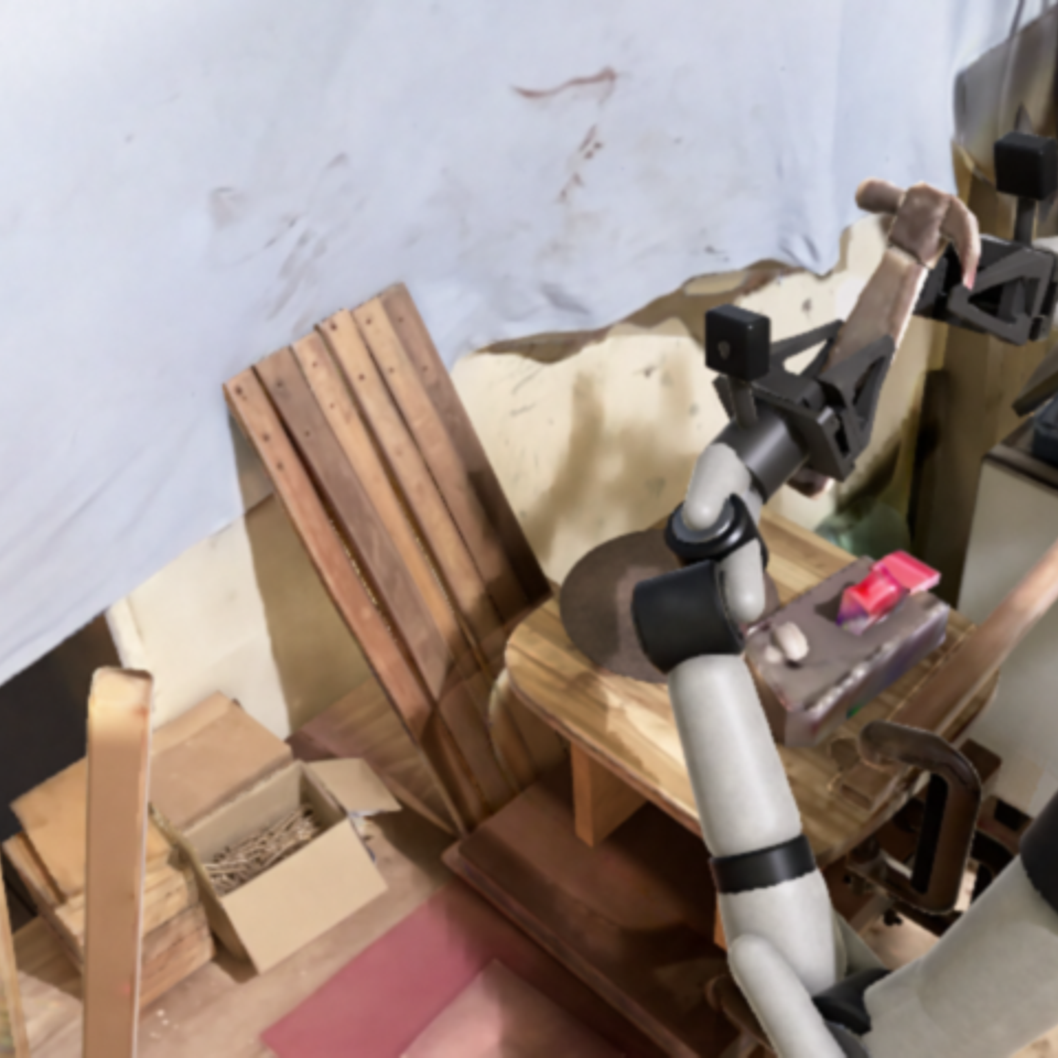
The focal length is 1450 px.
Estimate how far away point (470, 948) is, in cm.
122.9
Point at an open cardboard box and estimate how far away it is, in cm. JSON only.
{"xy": [316, 878], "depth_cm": 121.6}
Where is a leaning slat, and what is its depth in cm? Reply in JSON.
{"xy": [508, 538], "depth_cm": 132.9}
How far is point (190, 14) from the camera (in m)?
0.976
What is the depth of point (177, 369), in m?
1.128
